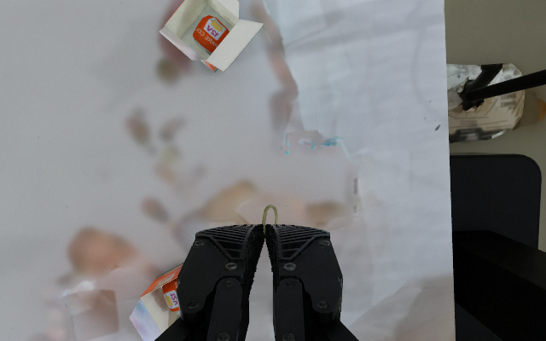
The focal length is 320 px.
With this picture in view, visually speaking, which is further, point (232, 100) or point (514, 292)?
point (514, 292)

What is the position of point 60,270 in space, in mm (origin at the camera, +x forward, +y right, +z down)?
(351, -229, 109)

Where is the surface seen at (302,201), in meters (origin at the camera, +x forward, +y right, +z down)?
(0.348, 0.032, 0.033)

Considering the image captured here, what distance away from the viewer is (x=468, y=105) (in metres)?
1.12

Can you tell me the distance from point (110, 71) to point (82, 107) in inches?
1.90

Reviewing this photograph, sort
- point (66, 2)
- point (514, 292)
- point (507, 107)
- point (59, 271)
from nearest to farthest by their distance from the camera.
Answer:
point (66, 2) → point (59, 271) → point (514, 292) → point (507, 107)

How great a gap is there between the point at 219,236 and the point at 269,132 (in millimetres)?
206

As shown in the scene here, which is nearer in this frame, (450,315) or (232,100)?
(232,100)

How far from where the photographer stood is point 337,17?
0.33 meters

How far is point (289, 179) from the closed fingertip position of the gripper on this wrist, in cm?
15.4

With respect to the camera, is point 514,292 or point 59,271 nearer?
point 59,271

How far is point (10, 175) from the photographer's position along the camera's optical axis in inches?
13.44

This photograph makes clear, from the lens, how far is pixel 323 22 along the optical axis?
13.12 inches

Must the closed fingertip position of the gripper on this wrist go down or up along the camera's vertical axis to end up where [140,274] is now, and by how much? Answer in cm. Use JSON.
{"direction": "down", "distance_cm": 8.0}

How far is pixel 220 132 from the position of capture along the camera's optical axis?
34.1cm

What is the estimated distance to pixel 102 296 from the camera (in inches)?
13.93

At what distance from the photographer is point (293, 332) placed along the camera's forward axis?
92 mm

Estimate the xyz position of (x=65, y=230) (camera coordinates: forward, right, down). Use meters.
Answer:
(0.347, -0.223, 0.064)

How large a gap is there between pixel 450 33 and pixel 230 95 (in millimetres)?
1176

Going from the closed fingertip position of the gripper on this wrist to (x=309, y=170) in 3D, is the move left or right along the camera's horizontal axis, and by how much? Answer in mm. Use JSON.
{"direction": "right", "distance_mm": 43}

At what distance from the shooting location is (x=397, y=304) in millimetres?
360

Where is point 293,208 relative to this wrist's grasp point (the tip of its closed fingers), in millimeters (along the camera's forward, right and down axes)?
(153, 26, 7)

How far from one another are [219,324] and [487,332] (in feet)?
3.75

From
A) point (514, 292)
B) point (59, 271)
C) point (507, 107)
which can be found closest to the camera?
point (59, 271)

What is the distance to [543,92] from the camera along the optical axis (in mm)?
1209

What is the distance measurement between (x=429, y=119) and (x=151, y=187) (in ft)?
1.00

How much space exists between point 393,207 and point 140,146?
0.913ft
